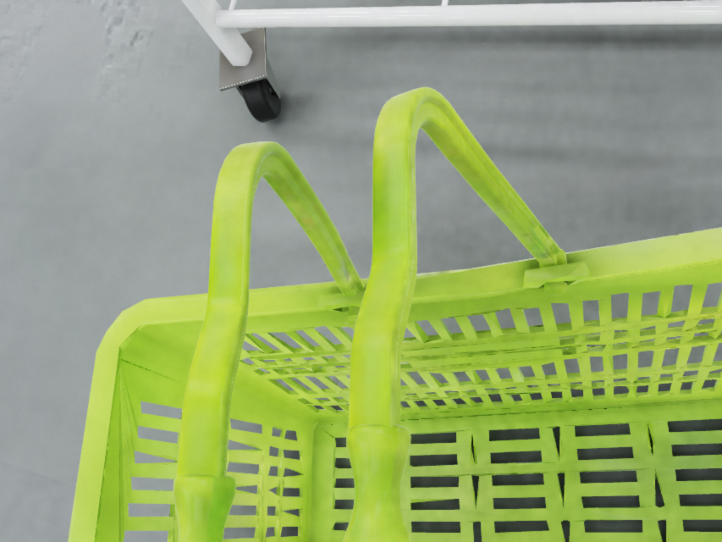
the surface at 250,230 z distance from camera = 15 cm
the surface at 110,524 vs the surface at 58,426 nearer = the surface at 110,524
deeper object, the white wire rack at 239,52 vs the green basket at 212,387 = the white wire rack
distance camera to the surface at 405,243 = 13 cm
the surface at 234,157 distance from viewpoint = 16 cm
point-to-point distance the surface at 250,230–the green basket at 212,387 = 4 cm
the surface at 82,152 z-depth = 64 cm
